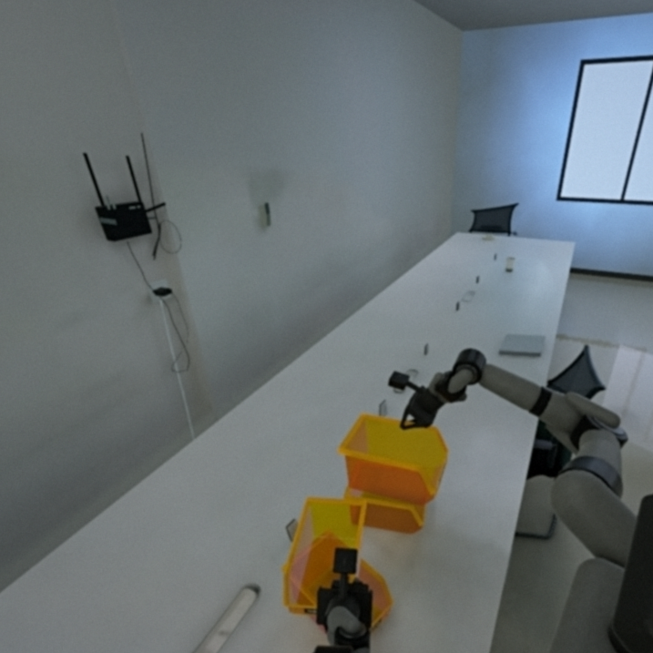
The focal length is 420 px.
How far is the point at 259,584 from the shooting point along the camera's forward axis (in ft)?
3.595

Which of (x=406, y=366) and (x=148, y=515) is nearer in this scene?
(x=148, y=515)

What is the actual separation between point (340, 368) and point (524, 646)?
4.562ft

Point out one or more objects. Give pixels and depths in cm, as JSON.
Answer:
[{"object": "cable port", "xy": [204, 650], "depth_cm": 96.4}, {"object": "yellow-orange bin", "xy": [386, 449], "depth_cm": 107.4}]

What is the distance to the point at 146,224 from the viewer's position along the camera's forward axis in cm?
192.8

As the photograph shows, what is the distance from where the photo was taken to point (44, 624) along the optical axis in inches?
42.53

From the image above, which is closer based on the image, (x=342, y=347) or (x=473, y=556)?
(x=473, y=556)

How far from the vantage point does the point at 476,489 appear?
4.233 feet

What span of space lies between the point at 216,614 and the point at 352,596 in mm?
497

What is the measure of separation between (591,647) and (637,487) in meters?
2.325

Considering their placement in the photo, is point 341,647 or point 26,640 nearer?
point 341,647

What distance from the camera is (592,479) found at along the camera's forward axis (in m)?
0.532

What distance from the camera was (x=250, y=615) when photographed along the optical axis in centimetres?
102.4

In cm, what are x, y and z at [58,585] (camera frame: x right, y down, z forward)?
(-69.4, 69.6, 117.4)

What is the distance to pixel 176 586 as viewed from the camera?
112.2 centimetres

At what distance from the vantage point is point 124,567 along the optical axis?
1.196 metres

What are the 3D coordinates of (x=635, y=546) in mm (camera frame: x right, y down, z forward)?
(298, 214, 354)

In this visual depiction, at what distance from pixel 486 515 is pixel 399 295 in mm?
1890
